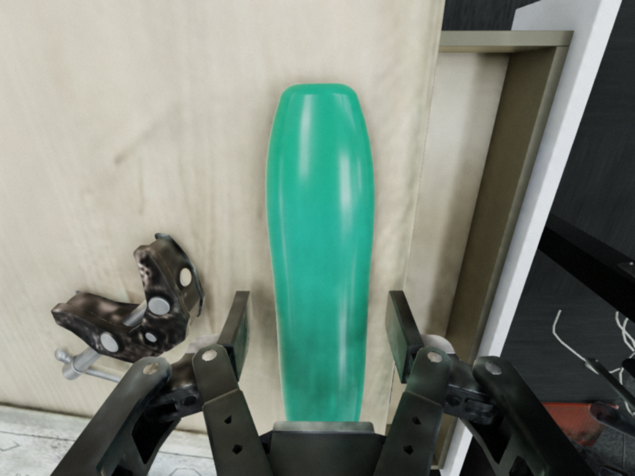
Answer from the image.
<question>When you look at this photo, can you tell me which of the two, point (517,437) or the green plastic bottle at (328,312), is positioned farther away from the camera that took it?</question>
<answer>the green plastic bottle at (328,312)</answer>
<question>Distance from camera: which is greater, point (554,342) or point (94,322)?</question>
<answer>point (554,342)</answer>
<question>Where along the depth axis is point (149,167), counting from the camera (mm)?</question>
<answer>143mm</answer>
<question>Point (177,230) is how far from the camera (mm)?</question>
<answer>157mm</answer>
